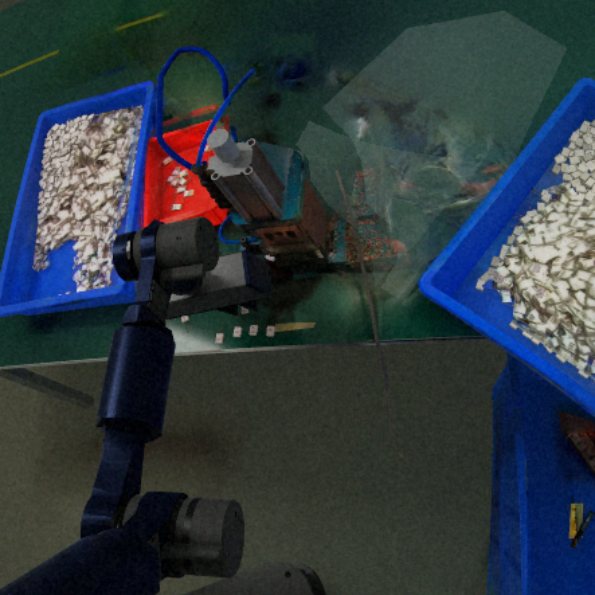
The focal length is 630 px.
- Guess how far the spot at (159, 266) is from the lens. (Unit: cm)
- Around 60.6 centimeters
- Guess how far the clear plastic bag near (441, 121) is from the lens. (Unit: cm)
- Around 86.1 centimeters
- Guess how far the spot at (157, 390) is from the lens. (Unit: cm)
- Around 53.0 centimeters
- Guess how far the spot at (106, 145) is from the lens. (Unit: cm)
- Around 112.0 centimeters
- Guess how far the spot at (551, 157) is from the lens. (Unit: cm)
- Around 86.8 centimeters
